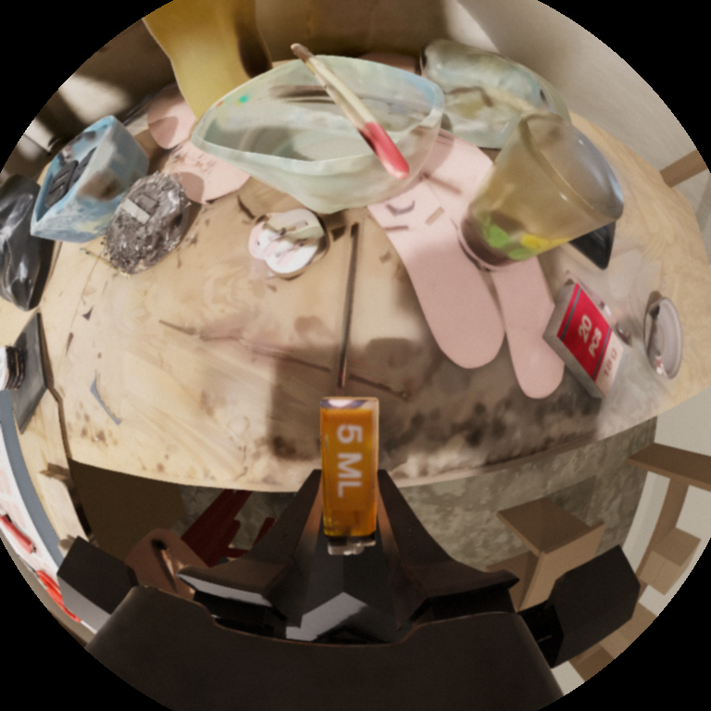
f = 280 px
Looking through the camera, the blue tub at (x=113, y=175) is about thirteen centimetres away.
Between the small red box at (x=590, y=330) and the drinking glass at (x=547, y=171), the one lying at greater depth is the small red box.
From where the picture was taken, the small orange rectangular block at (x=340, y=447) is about twelve centimetres away.
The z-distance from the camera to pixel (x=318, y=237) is seventeen centimetres.
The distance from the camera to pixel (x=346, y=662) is one centimetre.
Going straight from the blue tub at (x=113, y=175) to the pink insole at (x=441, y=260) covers twenty-seven centimetres.
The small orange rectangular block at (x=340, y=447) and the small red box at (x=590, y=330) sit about twenty-one centimetres from each other.
